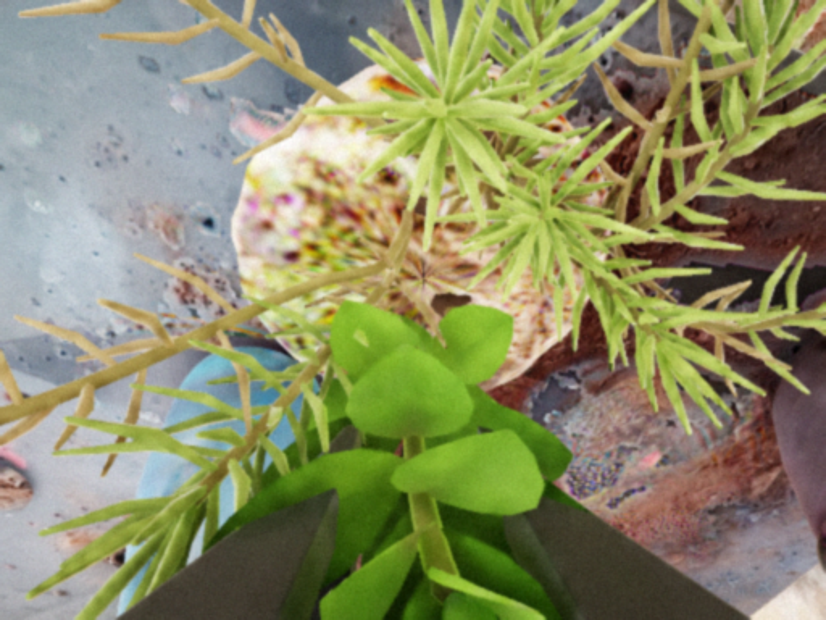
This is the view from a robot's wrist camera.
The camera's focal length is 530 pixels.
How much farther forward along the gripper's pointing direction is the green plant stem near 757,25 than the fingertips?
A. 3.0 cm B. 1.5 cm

A

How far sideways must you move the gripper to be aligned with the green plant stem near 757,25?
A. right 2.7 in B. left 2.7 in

A

